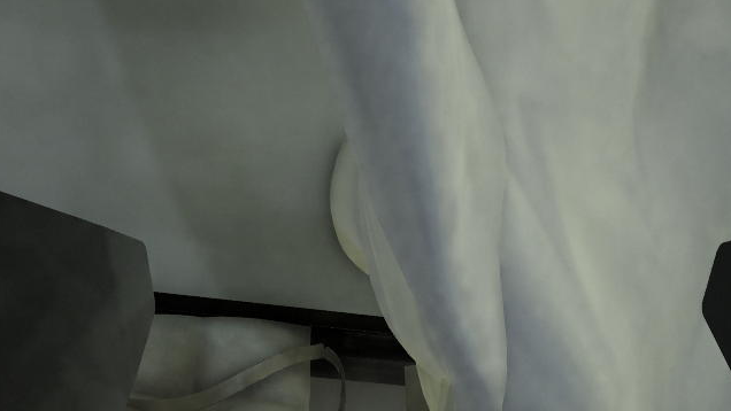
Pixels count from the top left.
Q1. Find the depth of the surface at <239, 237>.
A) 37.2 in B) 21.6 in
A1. B) 21.6 in

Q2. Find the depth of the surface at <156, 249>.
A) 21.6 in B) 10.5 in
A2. A) 21.6 in

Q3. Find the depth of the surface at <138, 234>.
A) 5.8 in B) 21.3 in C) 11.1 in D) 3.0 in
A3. B) 21.3 in

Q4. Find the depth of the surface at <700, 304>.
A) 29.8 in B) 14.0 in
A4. B) 14.0 in

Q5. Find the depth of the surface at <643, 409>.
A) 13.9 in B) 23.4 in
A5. A) 13.9 in

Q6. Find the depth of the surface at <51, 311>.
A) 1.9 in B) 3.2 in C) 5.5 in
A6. B) 3.2 in

